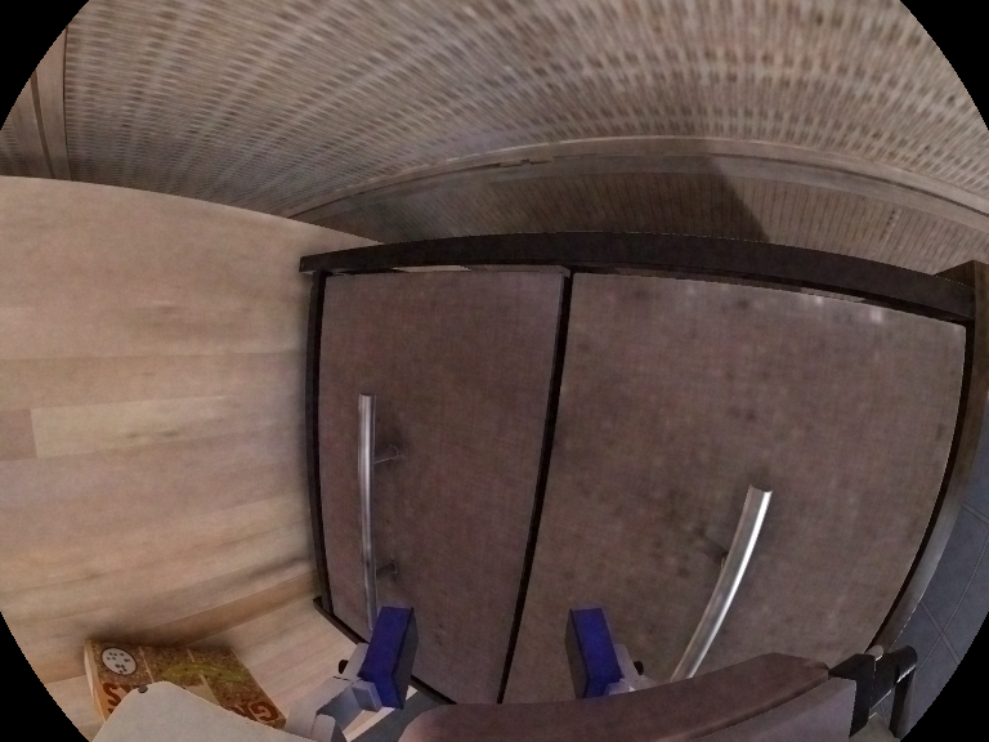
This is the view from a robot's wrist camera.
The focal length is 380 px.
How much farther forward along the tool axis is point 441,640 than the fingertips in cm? 10.5 cm
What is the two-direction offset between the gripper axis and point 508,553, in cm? right 0.9 cm, down 2.1 cm
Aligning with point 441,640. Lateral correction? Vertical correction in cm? left 4.0 cm, down 12.6 cm
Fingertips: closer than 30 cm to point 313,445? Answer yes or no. yes
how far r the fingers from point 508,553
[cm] 8.5 cm
